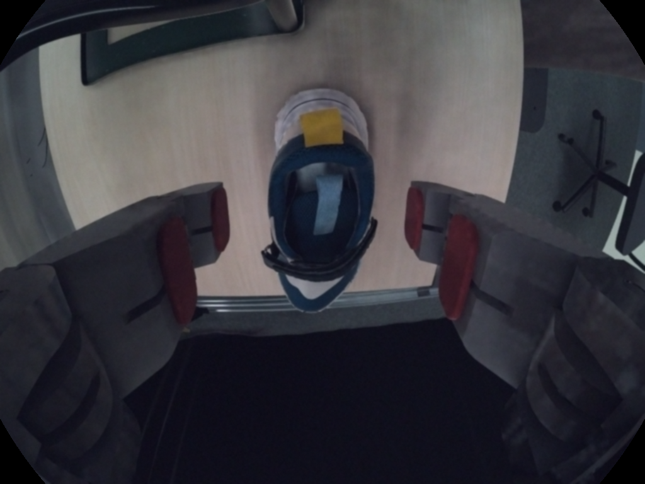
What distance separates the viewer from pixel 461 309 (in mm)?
64

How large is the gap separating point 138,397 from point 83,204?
134.7 centimetres

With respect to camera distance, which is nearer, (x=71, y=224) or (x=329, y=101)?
(x=329, y=101)

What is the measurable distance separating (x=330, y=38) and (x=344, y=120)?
0.290ft

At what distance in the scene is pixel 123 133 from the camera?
7.79 inches

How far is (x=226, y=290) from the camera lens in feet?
1.030

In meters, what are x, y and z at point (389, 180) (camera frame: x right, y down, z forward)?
(0.067, -0.061, 0.242)

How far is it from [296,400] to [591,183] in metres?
1.803

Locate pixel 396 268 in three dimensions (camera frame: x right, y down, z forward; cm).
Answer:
(9.1, 3.2, 30.1)

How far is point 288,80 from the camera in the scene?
0.622 ft

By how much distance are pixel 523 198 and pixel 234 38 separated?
1283 mm

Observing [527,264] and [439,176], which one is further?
[439,176]

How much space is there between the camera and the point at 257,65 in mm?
180

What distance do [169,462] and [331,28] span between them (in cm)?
142.5

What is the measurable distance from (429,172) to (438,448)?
1050mm

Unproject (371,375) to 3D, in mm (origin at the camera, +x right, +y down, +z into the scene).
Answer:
(224, 613, 1036)

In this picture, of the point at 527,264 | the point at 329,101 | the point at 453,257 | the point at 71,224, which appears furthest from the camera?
the point at 71,224

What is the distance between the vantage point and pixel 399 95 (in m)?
0.197

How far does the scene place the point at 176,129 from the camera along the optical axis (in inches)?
8.05

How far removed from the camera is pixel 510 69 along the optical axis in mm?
171

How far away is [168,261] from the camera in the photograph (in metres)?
0.056

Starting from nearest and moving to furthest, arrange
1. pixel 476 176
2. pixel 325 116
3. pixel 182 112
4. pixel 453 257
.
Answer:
1. pixel 453 257
2. pixel 325 116
3. pixel 182 112
4. pixel 476 176

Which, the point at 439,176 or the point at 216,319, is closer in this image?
the point at 439,176
